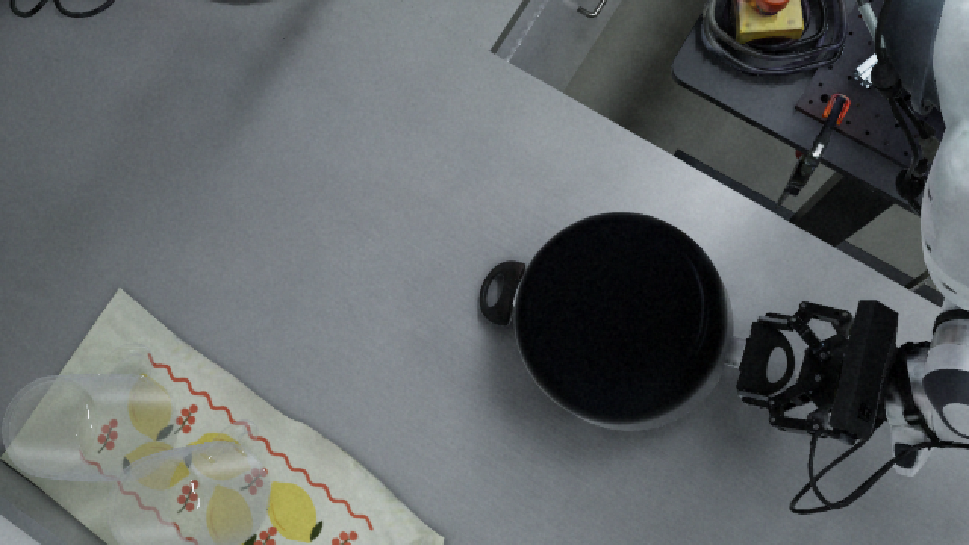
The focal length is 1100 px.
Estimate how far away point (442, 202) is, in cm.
140.8
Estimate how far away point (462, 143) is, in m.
1.422
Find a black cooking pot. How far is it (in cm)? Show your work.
Pixel: (660, 314)
Edges: (557, 404), (710, 259)
Apparent span = √((710 − 557)² + (404 − 259)²) = 211 px
Real span ≈ 23.0 cm
Depth = focal length × real span ÷ apparent span = 1100 × 23.0 ÷ 211 = 119.9 cm
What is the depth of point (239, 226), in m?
1.425
